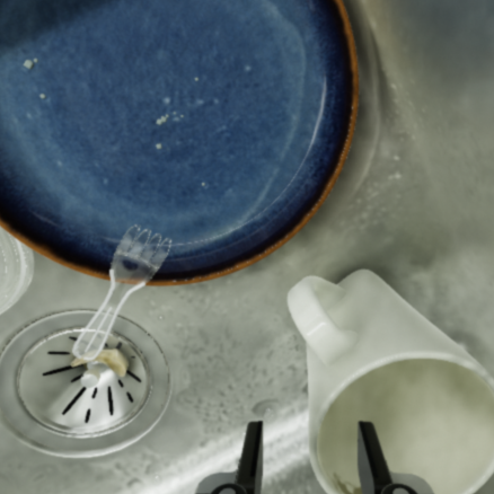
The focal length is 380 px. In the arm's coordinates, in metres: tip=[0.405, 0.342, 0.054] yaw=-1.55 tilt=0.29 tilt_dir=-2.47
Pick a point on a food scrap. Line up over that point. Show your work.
Food scrap: pixel (115, 355)
Where the gripper would land: (276, 306)
Error right in the picture ≈ -0.117 m
Error up in the picture ≈ -0.039 m
Picture right, in the arm's axes = (cos(yaw), sin(yaw)) = (cos(-1.55), sin(-1.55)) = (0.021, -1.000)
Picture up, in the arm's axes = (-sin(yaw), cos(yaw)) = (1.000, 0.021)
Move = error right × picture right + error up × picture up = -0.117 × (0.021, -1.000) + (-0.039) × (1.000, 0.021) = (-0.041, 0.116) m
Target = tip + move = (0.405, 0.342) + (-0.041, 0.116) = (0.364, 0.458) m
Length of the move = √((-0.041)² + 0.116²) = 0.123 m
Lined up before moving (within 0.02 m)? 0.123 ≥ 0.02, so no
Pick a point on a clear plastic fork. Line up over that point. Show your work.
Clear plastic fork: pixel (140, 272)
Where the gripper would land: (276, 306)
Error right in the picture ≈ -0.081 m
Error up in the picture ≈ 0.047 m
Picture right, in the arm's axes = (cos(yaw), sin(yaw)) = (cos(-1.55), sin(-1.55)) = (0.021, -1.000)
Picture up, in the arm's axes = (-sin(yaw), cos(yaw)) = (1.000, 0.021)
Move = error right × picture right + error up × picture up = -0.081 × (0.021, -1.000) + 0.047 × (1.000, 0.021) = (0.045, 0.082) m
Target = tip + move = (0.405, 0.342) + (0.045, 0.082) = (0.450, 0.424) m
Length of the move = √(0.045² + 0.082²) = 0.094 m
Lined up before moving (within 0.02 m)? 0.094 ≥ 0.02, so no
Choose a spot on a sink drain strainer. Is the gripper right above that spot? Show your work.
Sink drain strainer: pixel (69, 388)
Where the gripper would land: (276, 306)
Error right in the picture ≈ -0.153 m
Error up in the picture ≈ -0.067 m
Picture right, in the arm's axes = (cos(yaw), sin(yaw)) = (cos(-1.55), sin(-1.55)) = (0.021, -1.000)
Picture up, in the arm's axes = (-sin(yaw), cos(yaw)) = (1.000, 0.021)
Move = error right × picture right + error up × picture up = -0.153 × (0.021, -1.000) + (-0.067) × (1.000, 0.021) = (-0.070, 0.152) m
Target = tip + move = (0.405, 0.342) + (-0.070, 0.152) = (0.335, 0.494) m
Length of the move = √((-0.070)² + 0.152²) = 0.167 m
Lined up (within 0.02 m)? 0.167 ≥ 0.02, so no
